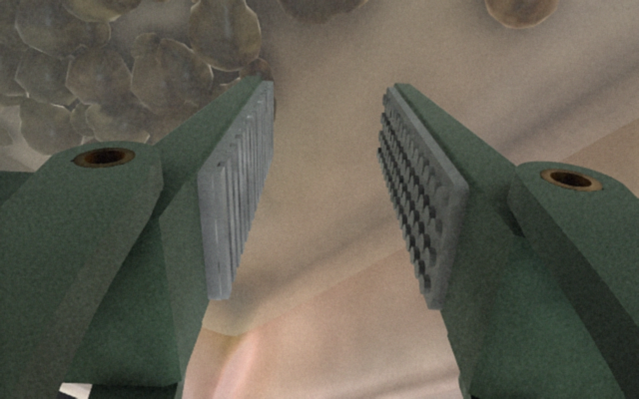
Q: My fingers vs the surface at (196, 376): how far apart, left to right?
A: Left 7.8 cm
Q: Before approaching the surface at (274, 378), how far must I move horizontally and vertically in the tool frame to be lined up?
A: Left 2.6 cm / down 14.6 cm
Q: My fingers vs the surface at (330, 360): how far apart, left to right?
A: Right 0.3 cm
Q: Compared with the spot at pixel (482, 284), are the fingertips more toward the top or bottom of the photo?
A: Top
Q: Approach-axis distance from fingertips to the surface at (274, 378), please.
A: 3.6 cm
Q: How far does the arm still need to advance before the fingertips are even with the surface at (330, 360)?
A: 1.9 cm
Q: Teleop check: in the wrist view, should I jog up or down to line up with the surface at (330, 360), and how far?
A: Down 11.4 cm
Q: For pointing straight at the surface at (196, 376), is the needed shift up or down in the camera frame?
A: Down
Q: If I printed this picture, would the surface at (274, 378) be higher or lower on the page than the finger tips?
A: Lower
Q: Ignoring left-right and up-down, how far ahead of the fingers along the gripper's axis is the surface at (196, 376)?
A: 6.3 cm
